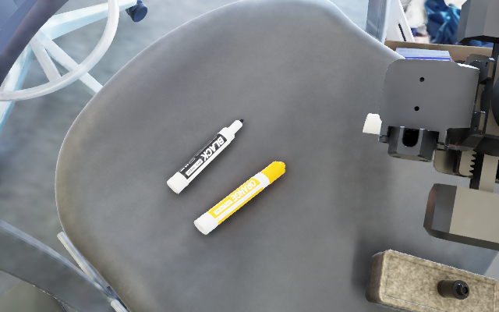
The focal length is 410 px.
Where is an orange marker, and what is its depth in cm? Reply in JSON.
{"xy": [205, 221], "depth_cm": 43.9}
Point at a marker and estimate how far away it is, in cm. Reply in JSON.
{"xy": [191, 165], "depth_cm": 46.3}
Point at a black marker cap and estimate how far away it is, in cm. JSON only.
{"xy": [459, 292], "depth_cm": 37.7}
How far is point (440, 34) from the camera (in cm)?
132.4
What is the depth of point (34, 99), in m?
1.266
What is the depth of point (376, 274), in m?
0.407
